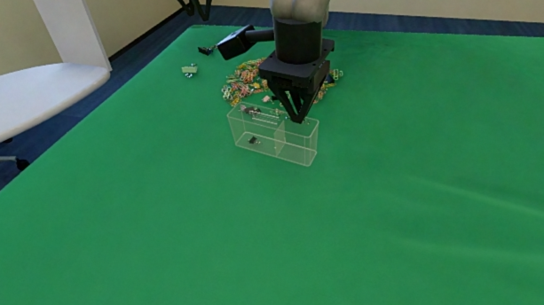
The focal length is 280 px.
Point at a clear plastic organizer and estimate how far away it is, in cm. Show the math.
Location: (251, 121)
Edge pixels: (229, 122), (316, 144)
Size in the image = √((316 - 229)² + (144 - 122)²) = 90 px
Physical size ≈ 14.9 cm
Depth = focal length · physical size / size in the image = 280 · 14.9 / 90 = 46.4 cm
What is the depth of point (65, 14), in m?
1.220
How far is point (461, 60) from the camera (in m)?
0.703
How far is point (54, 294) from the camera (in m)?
0.340
